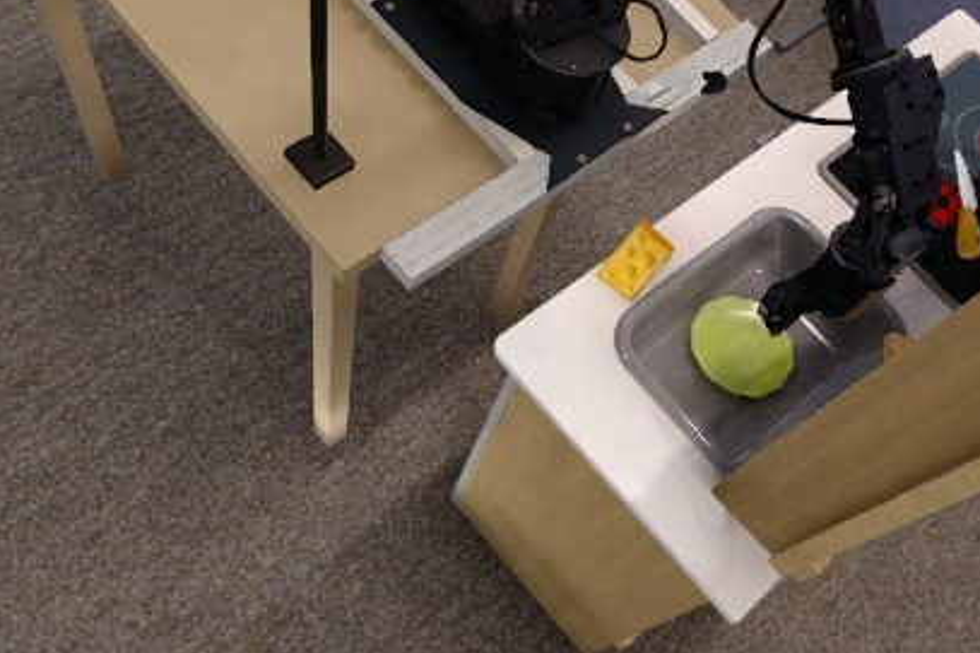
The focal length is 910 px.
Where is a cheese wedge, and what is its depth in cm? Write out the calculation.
Pixel: (632, 271)
Endpoints: (613, 289), (660, 233)
Span in the image = √((660 − 613)² + (289 − 233)²) = 73 px
True span ≈ 5.8 cm
Depth = focal length × true span ÷ span in the image = 910 × 5.8 ÷ 73 = 72.3 cm
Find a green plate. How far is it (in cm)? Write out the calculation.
Pixel: (747, 360)
Endpoints: (701, 308), (779, 387)
Span in the image = √((779 − 701)² + (387 − 308)²) = 111 px
True span ≈ 10.0 cm
Depth = focal length × true span ÷ span in the image = 910 × 10.0 ÷ 111 = 82.0 cm
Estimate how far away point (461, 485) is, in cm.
116.7
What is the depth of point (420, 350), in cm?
130.7
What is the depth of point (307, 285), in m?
1.303
